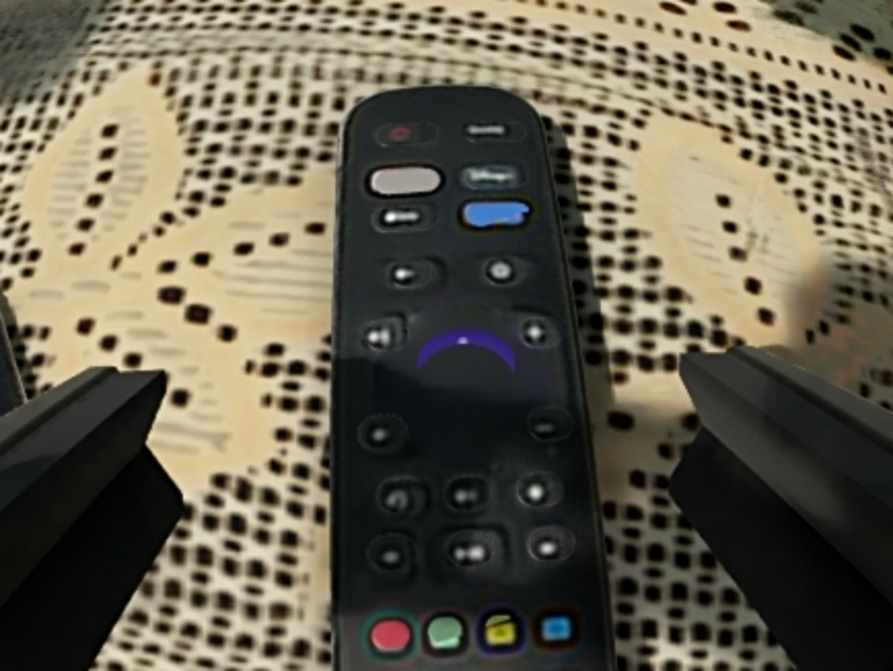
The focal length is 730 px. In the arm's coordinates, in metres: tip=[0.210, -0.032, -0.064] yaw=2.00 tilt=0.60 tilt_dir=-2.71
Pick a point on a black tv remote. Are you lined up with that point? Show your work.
Black tv remote: pixel (474, 484)
Going straight down, the gripper lands at: (424, 448)
Offset right in the image ≈ 0.009 m
Offset up in the image ≈ -0.007 m
Image right, in the arm's axes = (cos(yaw), sin(yaw)) = (cos(2.00), sin(2.00)) = (-0.416, 0.909)
Image up, in the arm's axes = (-sin(yaw), cos(yaw)) = (-0.909, -0.416)
Move = offset right × image right + offset up × image up = 0.009 × (-0.416, 0.909) + (-0.007) × (-0.909, -0.416) = (0.003, 0.011) m
Target = tip + move = (0.210, -0.032) + (0.003, 0.011) = (0.213, -0.021) m
Length of the move = √(0.003² + 0.011²) = 0.011 m
Lined up (within 0.02 m)? 0.011 < 0.02, so yes
